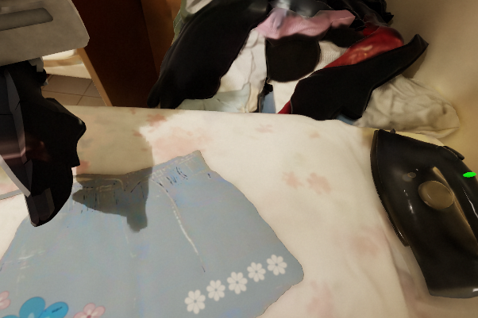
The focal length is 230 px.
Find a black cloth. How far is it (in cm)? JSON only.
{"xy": [298, 55], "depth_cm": 57.2}
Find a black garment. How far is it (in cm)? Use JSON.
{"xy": [183, 74], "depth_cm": 59.4}
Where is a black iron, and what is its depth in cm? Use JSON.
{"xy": [433, 208], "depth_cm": 35.2}
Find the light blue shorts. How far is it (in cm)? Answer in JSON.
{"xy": [139, 262], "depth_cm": 31.3}
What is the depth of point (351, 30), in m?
0.567
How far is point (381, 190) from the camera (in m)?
0.400
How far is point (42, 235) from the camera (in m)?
0.329
